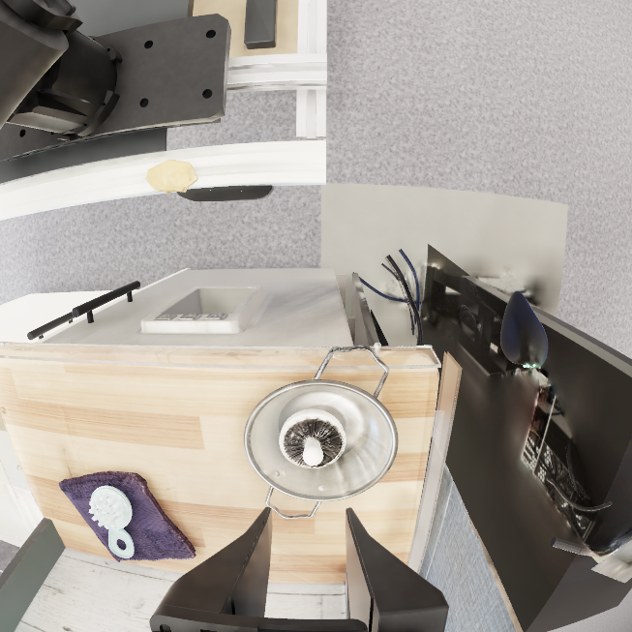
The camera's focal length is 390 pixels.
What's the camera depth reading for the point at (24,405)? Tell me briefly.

0.276 m.

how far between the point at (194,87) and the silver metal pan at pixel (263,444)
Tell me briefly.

Close to 0.236 m.

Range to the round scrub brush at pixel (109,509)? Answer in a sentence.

The camera is 0.271 m from the round scrub brush at pixel (109,509).

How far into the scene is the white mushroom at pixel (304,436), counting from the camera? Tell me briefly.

It's roughly 0.245 m from the lens.

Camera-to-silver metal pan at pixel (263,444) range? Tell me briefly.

About 0.260 m from the camera.

